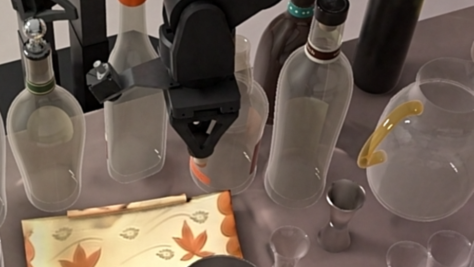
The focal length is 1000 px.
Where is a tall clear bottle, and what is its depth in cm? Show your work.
Pixel: (317, 130)
Edge pixels: (274, 106), (344, 119)
Apparent size = sqrt((344 - 274)^2 + (119 - 106)^2) = 71 px
True size ≈ 7.5 cm
Distance from the camera = focal length * true size / apparent size = 1000 * 7.5 / 71 = 105.6 cm
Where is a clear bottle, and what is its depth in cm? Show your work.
Pixel: (42, 147)
Edge pixels: (8, 138), (85, 125)
Apparent size = sqrt((85 - 8)^2 + (138 - 125)^2) = 78 px
True size ≈ 8.5 cm
Distance from the camera = focal length * true size / apparent size = 1000 * 8.5 / 78 = 109.0 cm
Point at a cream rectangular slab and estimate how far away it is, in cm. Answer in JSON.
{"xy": [131, 251], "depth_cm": 114.8}
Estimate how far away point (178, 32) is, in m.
0.877
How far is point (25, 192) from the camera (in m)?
1.208
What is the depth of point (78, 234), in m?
1.156
